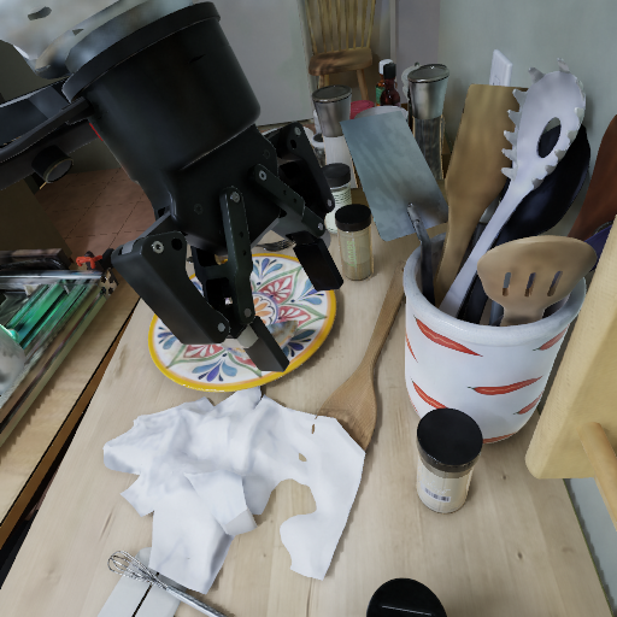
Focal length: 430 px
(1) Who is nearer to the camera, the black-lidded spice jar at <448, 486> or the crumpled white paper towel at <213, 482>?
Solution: The black-lidded spice jar
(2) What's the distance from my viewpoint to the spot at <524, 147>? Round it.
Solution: Approximately 37cm
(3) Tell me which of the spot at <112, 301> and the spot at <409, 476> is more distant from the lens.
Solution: The spot at <112, 301>
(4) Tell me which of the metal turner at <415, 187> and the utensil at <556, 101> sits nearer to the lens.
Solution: The utensil
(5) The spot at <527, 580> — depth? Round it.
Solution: Approximately 35cm
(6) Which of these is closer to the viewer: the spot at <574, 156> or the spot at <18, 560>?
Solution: The spot at <574, 156>
